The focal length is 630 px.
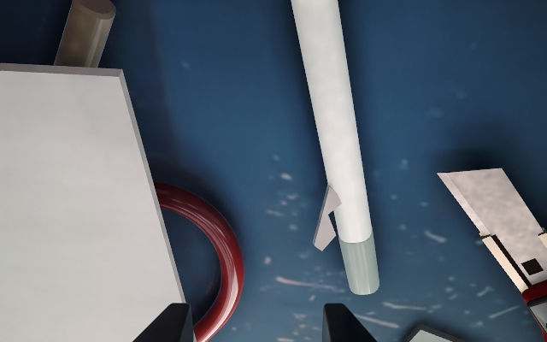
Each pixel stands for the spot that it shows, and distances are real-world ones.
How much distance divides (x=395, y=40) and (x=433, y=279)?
3.89 inches

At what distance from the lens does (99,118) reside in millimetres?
153

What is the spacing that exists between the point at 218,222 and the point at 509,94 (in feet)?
0.325

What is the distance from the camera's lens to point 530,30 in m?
0.167

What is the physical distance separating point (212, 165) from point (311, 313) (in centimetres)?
8.1

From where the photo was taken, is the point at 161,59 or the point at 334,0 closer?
the point at 334,0

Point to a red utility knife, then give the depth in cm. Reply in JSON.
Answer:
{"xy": [528, 252], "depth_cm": 20.8}

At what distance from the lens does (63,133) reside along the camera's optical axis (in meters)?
0.158

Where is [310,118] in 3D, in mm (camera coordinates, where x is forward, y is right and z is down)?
(191, 11, -16)

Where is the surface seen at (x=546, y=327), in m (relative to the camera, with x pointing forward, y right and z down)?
(0.219, 0.095, 0.055)

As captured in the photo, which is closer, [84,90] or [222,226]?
[84,90]

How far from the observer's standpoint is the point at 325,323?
0.122 m

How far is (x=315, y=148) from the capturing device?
0.198 metres

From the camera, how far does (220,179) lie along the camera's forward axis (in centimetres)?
20.9

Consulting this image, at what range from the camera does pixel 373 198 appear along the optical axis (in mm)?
209

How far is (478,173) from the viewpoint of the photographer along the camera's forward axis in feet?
0.622

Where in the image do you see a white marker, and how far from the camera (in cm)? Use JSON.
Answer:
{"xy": [312, 36], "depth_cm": 16.1}

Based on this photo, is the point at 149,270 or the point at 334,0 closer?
the point at 334,0

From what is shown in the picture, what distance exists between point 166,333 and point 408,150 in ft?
0.357
